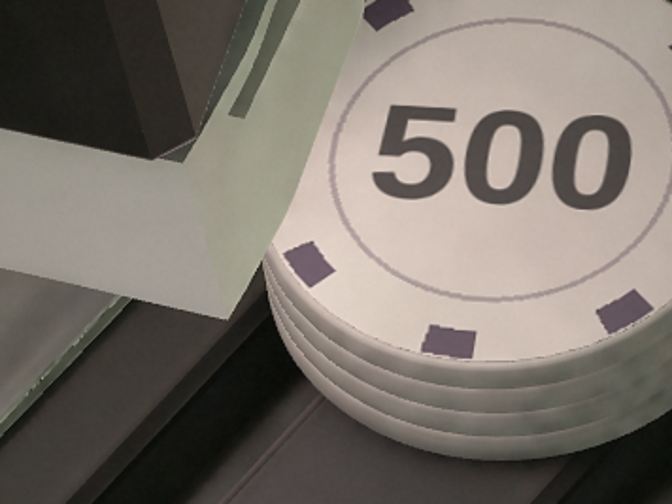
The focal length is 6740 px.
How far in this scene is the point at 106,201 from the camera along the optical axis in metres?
0.406

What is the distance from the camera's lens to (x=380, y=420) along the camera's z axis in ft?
1.731

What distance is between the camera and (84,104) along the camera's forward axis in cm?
39.4

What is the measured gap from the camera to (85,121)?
0.396 meters

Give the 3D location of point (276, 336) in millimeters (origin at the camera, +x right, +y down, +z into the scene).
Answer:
(-5, 7, 546)

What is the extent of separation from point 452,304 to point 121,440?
0.101 ft

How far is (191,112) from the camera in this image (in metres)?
0.396

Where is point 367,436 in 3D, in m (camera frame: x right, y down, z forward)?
(0.002, 0.015, 0.531)

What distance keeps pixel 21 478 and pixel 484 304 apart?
0.041 meters

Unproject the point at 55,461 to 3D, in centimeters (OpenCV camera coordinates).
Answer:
(-2.2, 1.7, 53.2)

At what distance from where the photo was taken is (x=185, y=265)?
0.410 meters

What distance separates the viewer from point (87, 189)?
40.5cm

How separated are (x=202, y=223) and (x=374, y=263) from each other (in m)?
0.119

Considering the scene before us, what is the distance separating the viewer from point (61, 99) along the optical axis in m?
0.395

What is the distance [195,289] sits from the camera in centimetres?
41.3
